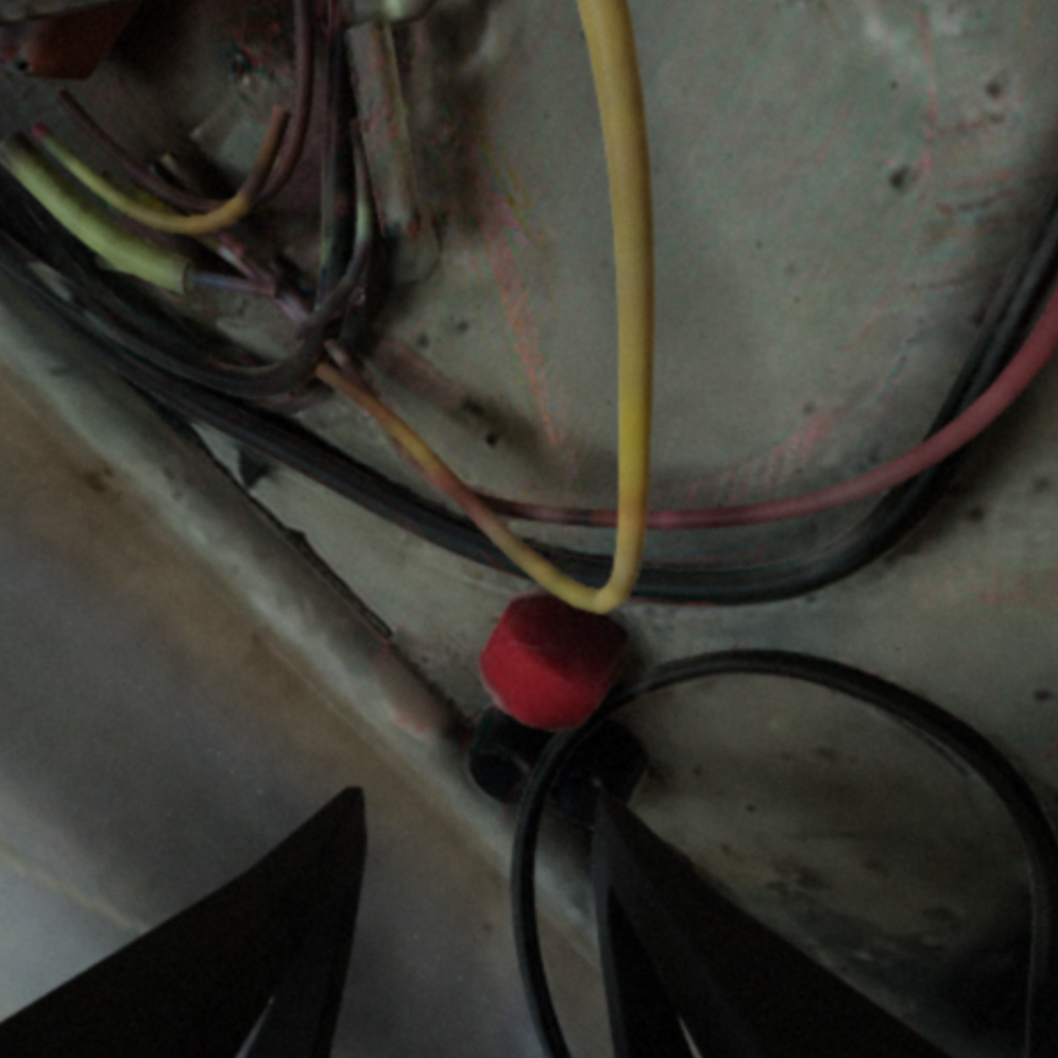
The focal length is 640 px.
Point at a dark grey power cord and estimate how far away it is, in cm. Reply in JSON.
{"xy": [1054, 984], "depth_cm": 12.0}
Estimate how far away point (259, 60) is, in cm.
10.5
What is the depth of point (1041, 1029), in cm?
12.1
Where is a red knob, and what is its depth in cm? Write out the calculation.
Pixel: (540, 637)
Endpoints: (496, 627), (609, 689)
Size in pixels = √((609 - 496)² + (689 - 627)²) = 129 px
Actual size ≈ 2.7 cm
Depth = focal length × actual size / size in pixels = 640 × 2.7 / 129 = 13.4 cm
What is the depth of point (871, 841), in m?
0.141
